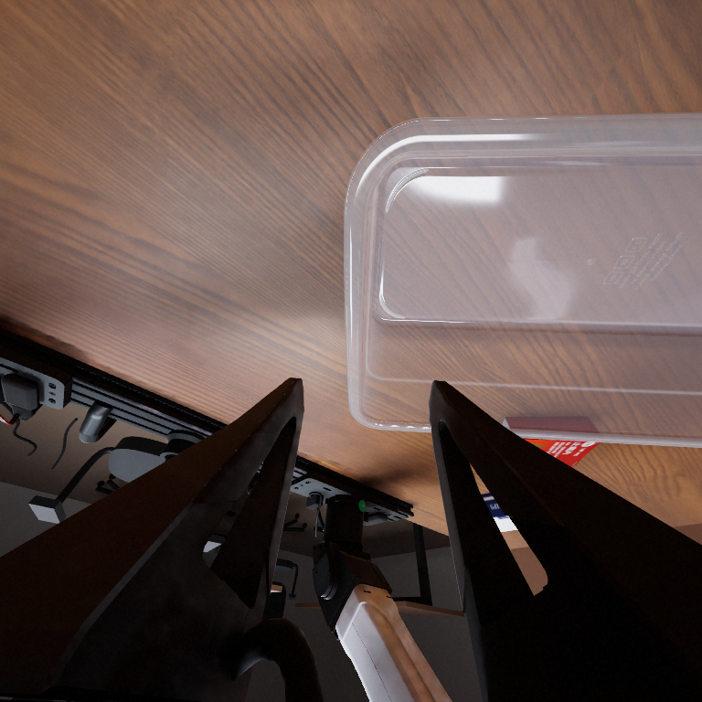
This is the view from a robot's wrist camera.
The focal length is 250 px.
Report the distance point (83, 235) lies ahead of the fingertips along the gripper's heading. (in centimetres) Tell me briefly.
About 11.5 cm, forward only.
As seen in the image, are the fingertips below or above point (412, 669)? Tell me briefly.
The fingertips appear above point (412, 669) in the image.
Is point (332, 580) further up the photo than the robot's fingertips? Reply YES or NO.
NO.
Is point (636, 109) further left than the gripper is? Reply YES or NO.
NO
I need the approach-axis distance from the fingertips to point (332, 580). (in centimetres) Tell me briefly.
1.5 cm.
